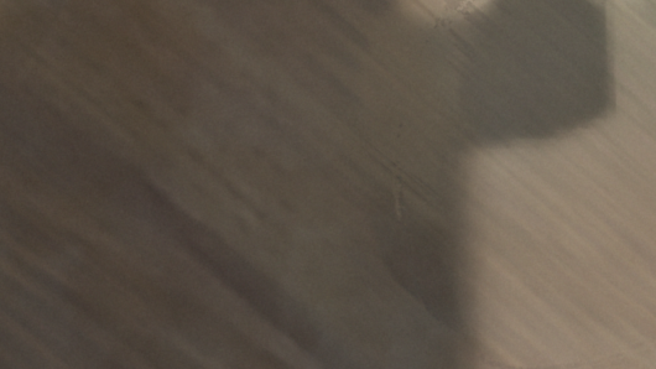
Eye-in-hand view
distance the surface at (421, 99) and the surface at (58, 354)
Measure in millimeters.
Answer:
106
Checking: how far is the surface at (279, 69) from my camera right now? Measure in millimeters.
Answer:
232
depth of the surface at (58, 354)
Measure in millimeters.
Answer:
215
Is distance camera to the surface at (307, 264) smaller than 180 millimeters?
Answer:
No
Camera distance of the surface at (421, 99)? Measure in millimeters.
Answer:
238
